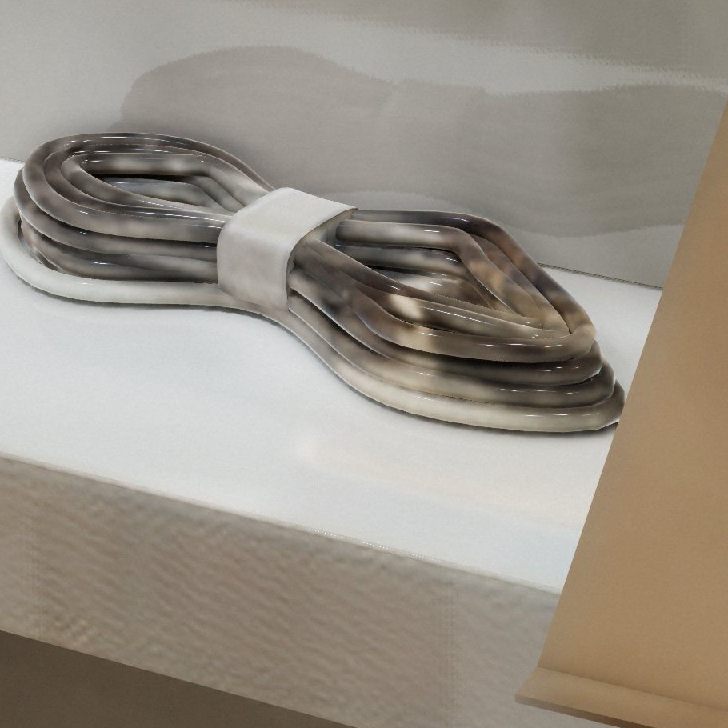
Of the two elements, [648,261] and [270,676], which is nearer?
[270,676]

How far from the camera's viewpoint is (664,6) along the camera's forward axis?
0.69 m

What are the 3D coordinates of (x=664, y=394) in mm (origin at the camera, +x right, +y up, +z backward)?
(44, -4, -452)

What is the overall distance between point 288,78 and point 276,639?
159mm

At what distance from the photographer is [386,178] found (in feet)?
2.46

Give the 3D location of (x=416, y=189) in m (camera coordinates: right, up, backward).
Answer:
(0.013, 0.042, -0.747)

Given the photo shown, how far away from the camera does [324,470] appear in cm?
65.8

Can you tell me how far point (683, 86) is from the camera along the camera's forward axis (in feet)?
2.30

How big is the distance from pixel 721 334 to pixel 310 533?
19.8 centimetres

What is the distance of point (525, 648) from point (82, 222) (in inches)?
6.62

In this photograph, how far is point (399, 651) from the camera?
64.0 cm

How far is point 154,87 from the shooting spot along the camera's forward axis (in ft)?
2.53

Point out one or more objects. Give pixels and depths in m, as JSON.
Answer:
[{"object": "coiled cable", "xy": [437, 322], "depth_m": 0.679}]

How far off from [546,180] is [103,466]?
0.14m

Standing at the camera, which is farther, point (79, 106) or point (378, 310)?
point (79, 106)

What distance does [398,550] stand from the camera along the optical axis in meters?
0.63

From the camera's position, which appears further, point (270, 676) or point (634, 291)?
point (634, 291)

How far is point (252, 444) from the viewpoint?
0.67 meters
